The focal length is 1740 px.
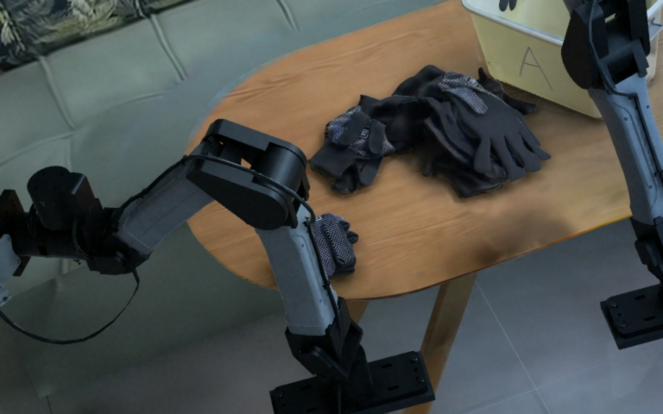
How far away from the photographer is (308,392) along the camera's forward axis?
2.30m

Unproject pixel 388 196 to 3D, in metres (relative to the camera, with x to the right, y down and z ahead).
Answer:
(0.083, -0.016, 2.567)

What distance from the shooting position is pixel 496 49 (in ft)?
8.69

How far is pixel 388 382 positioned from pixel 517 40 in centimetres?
60.3

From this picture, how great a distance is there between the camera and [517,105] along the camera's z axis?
263.5cm

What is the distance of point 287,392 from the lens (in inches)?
90.89

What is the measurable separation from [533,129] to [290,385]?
1.922 ft

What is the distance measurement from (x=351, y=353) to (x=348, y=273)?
233 millimetres

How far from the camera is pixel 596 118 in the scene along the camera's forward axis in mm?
2608

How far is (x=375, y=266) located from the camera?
246.8 centimetres

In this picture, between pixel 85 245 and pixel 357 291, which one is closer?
pixel 85 245

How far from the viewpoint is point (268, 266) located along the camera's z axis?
8.223 feet

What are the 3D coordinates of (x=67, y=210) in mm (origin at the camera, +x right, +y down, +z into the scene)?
(-328, 5, 2167)

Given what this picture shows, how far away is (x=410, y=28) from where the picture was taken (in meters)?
2.85

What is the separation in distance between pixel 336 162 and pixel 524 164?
0.29 meters

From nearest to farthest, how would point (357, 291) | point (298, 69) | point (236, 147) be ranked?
1. point (236, 147)
2. point (357, 291)
3. point (298, 69)
